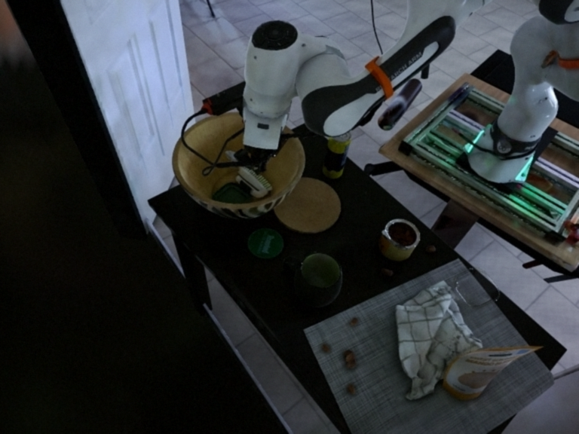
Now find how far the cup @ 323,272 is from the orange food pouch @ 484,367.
As the crow flies, the orange food pouch @ 484,367 to the cup @ 323,272 is 369 mm.
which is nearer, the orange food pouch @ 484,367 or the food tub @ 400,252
In this photo, of the orange food pouch @ 484,367 and the food tub @ 400,252, the one closer to the camera is the orange food pouch.
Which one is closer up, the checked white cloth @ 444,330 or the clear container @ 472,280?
In this photo, of the checked white cloth @ 444,330 and the clear container @ 472,280, the one closer to the camera is the checked white cloth.
